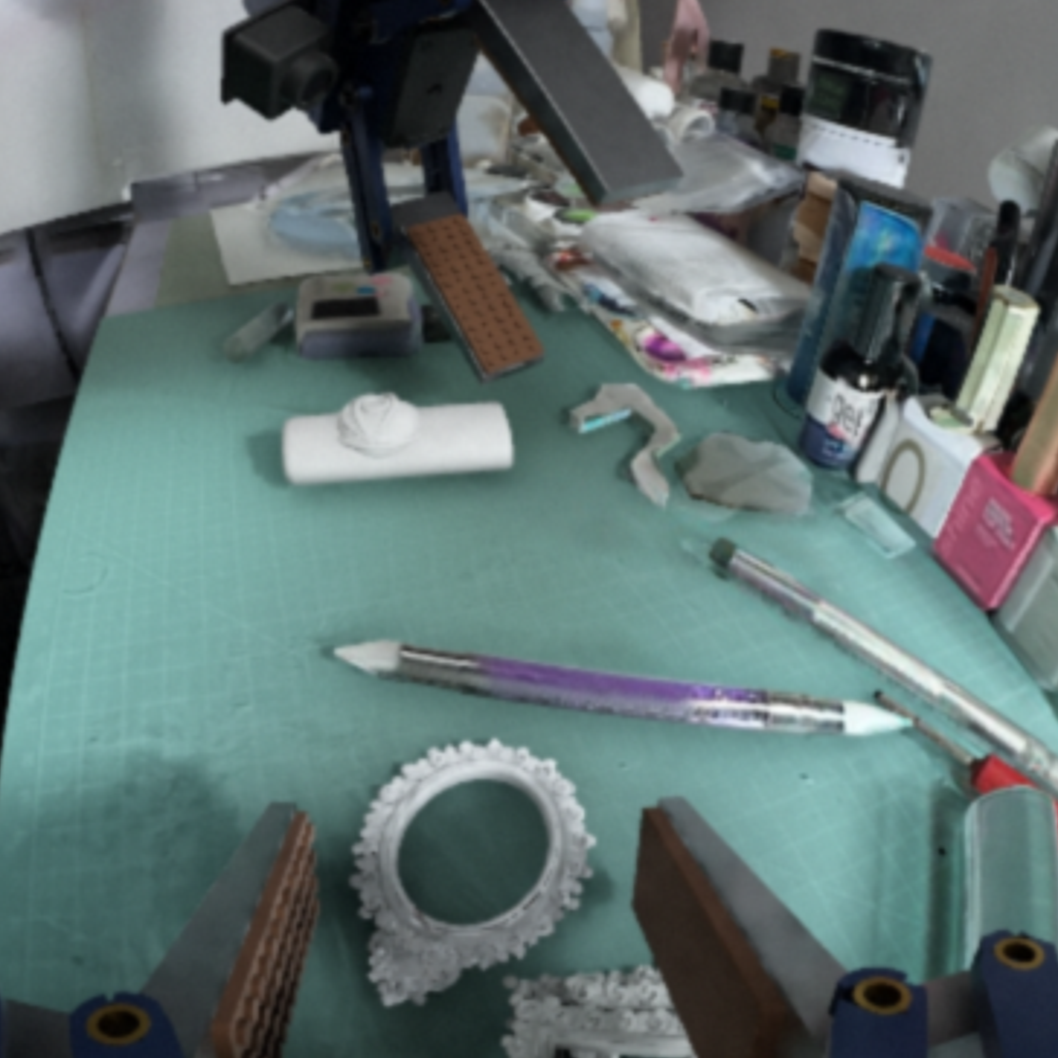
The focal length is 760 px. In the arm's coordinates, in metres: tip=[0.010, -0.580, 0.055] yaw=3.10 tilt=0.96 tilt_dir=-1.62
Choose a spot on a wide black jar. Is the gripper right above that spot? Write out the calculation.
Wide black jar: at (850, 77)
Spot straight below the gripper: (474, 888)
Error right in the image ≈ 0.171 m
Error up in the image ≈ 0.261 m
Image right, in the arm's axes = (cos(yaw), sin(yaw)) = (cos(3.10), sin(3.10)) = (-0.999, 0.042)
Image up, in the arm's axes = (-sin(yaw), cos(yaw)) = (-0.042, -0.999)
Move = error right * image right + error up * image up = 0.171 * (-0.999, 0.042) + 0.261 * (-0.042, -0.999) = (-0.182, -0.254) m
New position = tip + move = (0.010, -0.580) + (-0.182, -0.254) = (-0.172, -0.834) m
Length of the move = sqrt((-0.182)^2 + (-0.254)^2) = 0.312 m
Lined up (within 0.02 m)? 0.312 >= 0.02, so no
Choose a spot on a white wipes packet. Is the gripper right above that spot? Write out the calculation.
White wipes packet: at (704, 280)
Spot straight below the gripper: (474, 888)
Error right in the image ≈ 0.097 m
Error up in the image ≈ 0.212 m
Image right, in the arm's axes = (cos(yaw), sin(yaw)) = (cos(3.10), sin(3.10)) = (-0.999, 0.042)
Image up, in the arm's axes = (-sin(yaw), cos(yaw)) = (-0.042, -0.999)
Move = error right * image right + error up * image up = 0.097 * (-0.999, 0.042) + 0.212 * (-0.042, -0.999) = (-0.106, -0.208) m
New position = tip + move = (0.010, -0.580) + (-0.106, -0.208) = (-0.096, -0.788) m
Length of the move = sqrt((-0.106)^2 + (-0.208)^2) = 0.233 m
Lined up (within 0.02 m)? 0.233 >= 0.02, so no
